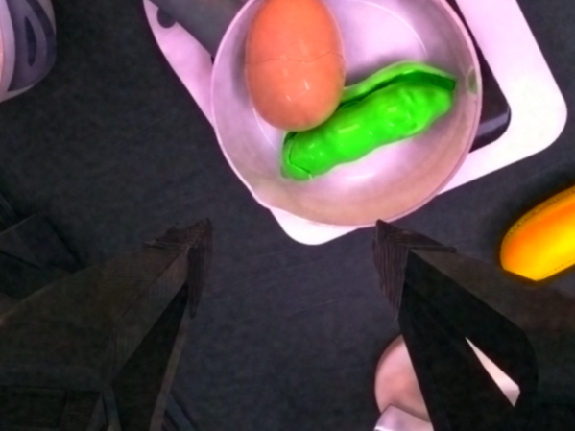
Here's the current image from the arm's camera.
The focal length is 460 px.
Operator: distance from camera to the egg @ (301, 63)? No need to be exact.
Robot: around 17cm
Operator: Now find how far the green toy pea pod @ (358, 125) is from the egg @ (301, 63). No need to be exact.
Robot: around 4cm
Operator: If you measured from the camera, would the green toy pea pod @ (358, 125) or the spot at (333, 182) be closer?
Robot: the green toy pea pod @ (358, 125)
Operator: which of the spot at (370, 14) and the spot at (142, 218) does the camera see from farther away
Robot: the spot at (142, 218)
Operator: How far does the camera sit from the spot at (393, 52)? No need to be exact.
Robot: around 21cm
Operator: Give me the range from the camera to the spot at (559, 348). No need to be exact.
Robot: around 7cm
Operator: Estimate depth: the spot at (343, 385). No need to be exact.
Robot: around 37cm
